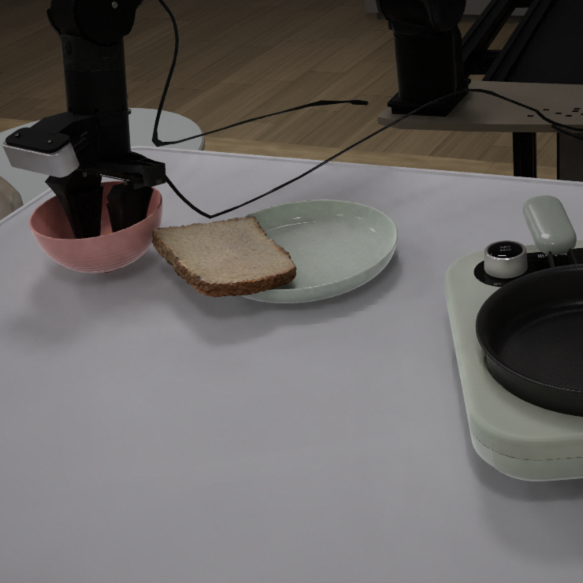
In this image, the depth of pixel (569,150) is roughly one hundred forty centimetres.
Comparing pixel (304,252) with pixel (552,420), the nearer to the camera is pixel (552,420).
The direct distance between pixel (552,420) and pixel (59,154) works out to forty-nine centimetres.
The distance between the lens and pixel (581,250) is eighty-three centimetres.
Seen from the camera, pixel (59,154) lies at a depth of ninety-two centimetres.
